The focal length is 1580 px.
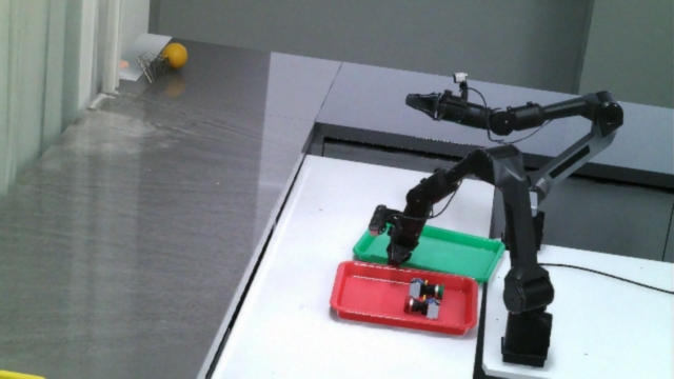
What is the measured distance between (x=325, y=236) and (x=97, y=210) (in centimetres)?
56.3

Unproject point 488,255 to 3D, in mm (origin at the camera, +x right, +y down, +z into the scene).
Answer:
(360, 157, 3757)

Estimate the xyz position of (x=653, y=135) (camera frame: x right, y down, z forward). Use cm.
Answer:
(88.3, -15.1, 440.3)

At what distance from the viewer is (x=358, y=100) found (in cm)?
441.3

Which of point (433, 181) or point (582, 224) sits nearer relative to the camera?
point (433, 181)

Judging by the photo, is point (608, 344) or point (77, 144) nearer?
point (608, 344)

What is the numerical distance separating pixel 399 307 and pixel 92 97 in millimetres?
1274

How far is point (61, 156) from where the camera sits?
380.0 cm

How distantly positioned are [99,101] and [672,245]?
62.08 inches

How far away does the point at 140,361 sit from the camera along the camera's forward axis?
9.556 ft

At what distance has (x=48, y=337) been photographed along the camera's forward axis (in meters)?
2.961

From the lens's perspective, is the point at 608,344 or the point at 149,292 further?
the point at 608,344

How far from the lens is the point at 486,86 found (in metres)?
4.651

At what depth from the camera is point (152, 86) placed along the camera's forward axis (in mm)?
4343

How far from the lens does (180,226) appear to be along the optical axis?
137.39 inches

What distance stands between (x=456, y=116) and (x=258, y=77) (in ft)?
3.218

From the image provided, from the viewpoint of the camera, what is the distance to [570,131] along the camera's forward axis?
14.311 feet
